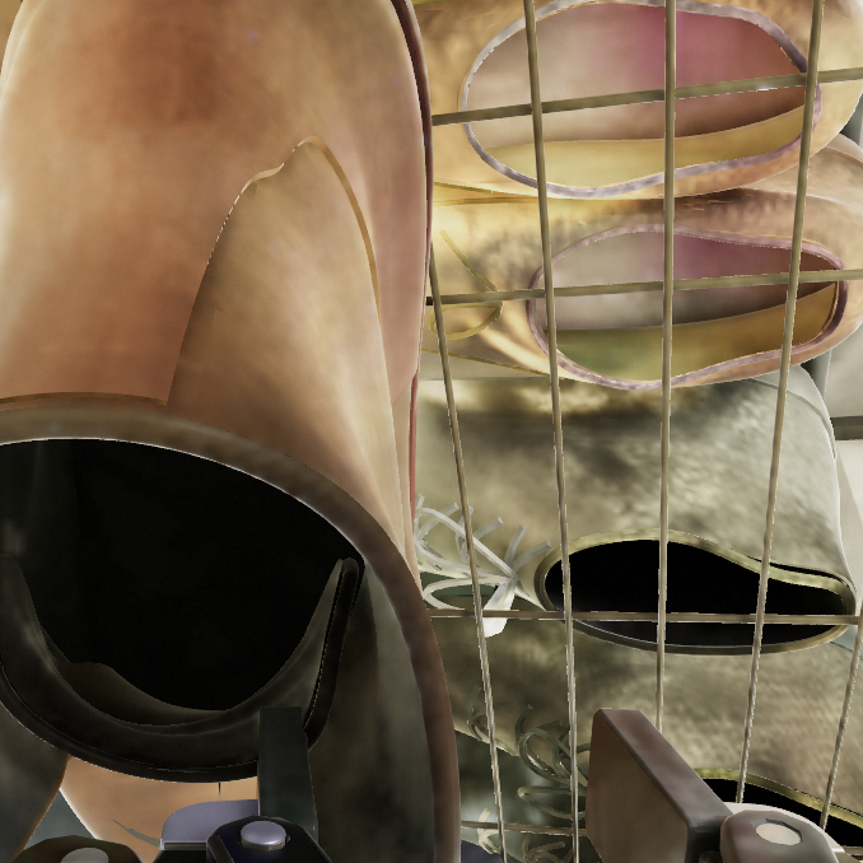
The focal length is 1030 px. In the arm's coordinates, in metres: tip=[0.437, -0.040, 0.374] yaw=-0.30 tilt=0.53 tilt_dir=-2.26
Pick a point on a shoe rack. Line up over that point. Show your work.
Shoe rack: pixel (536, 110)
Spot straight below the gripper: (508, 116)
Offset right in the picture: about 0.004 m
Offset up in the picture: about 0.060 m
Picture right, in the arm's axes = (cos(yaw), sin(yaw)) = (cos(-0.30), sin(-0.30)) = (0.955, -0.296)
Picture up, in the arm's axes = (-sin(yaw), cos(yaw)) = (0.296, 0.955)
Move = offset right * picture right + offset up * picture up = 0.004 * (0.955, -0.296) + 0.060 * (0.296, 0.955) = (0.022, 0.056) m
New position = tip + move = (0.437, -0.040) + (0.022, 0.056) = (0.459, 0.016) m
Distance to move = sqrt(0.022^2 + 0.056^2) = 0.060 m
Lined up already (within 0.02 m)? 0.060 >= 0.02, so no
